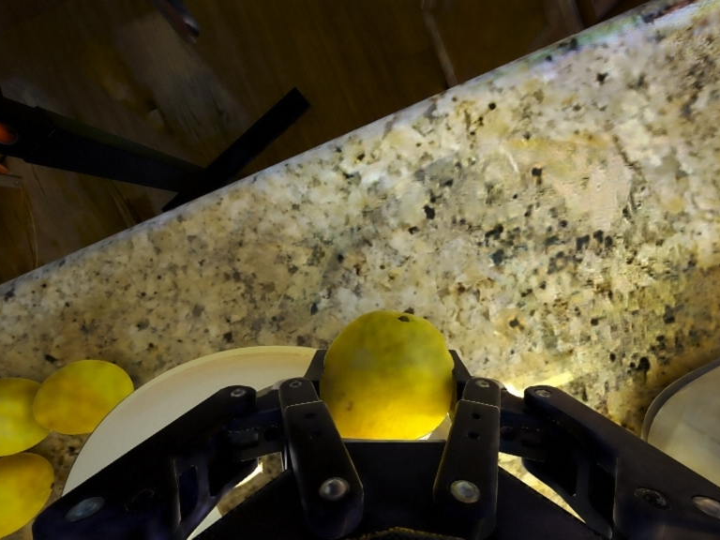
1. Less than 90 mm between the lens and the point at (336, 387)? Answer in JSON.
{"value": false}
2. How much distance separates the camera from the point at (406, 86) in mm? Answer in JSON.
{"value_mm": 1137}
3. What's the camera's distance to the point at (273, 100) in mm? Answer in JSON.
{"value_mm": 1170}
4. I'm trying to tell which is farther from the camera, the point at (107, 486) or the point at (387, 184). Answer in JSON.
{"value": "point at (387, 184)"}
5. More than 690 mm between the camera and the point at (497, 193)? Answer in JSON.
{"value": false}
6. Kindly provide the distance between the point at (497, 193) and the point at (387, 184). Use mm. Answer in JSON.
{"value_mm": 97}
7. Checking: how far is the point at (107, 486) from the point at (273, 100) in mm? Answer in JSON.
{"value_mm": 1291}
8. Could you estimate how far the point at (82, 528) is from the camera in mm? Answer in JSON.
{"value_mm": 63}
